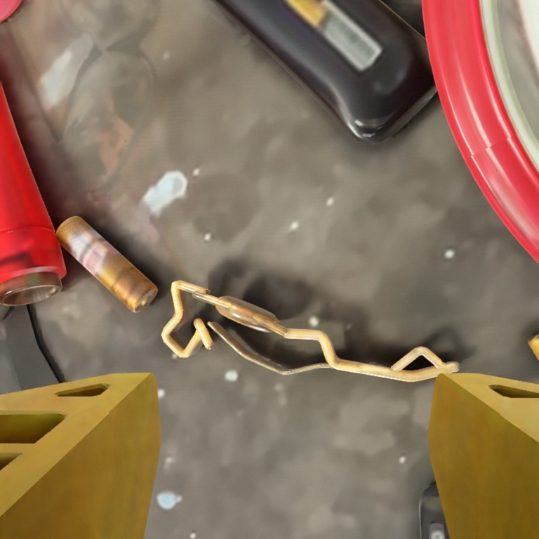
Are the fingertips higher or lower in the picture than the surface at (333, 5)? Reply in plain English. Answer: The fingertips are lower in the picture.
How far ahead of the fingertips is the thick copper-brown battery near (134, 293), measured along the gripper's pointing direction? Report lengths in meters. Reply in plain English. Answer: Along the tool axis, the thick copper-brown battery near (134, 293) sits beyond the tool tip by 0.141 meters.
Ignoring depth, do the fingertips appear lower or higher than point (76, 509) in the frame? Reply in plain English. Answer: The fingertips are higher in the frame.
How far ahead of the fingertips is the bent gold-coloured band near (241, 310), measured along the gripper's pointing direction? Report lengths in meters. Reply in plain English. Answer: Along the tool axis, the bent gold-coloured band near (241, 310) sits beyond the tool tip by 0.119 meters.
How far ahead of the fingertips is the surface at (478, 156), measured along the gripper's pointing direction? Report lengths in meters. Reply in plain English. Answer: Along the tool axis, the surface at (478, 156) sits beyond the tool tip by 0.111 meters.
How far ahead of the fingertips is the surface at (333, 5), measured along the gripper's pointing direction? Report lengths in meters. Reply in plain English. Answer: Along the tool axis, the surface at (333, 5) sits beyond the tool tip by 0.174 meters.
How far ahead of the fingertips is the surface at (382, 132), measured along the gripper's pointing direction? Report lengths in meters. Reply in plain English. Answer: Along the tool axis, the surface at (382, 132) sits beyond the tool tip by 0.150 meters.
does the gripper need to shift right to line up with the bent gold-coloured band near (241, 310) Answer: no
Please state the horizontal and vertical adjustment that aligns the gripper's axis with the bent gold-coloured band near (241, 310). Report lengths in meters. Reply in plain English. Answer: To center the bent gold-coloured band near (241, 310) on the tool axis, the gripper moves 0.014 meters left and 0.050 meters down.
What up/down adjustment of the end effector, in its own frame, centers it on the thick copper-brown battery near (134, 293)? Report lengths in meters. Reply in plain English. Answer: The up/down move of the end effector in its own frame that lines it up with the thick copper-brown battery near (134, 293) is 0.054 meters down.
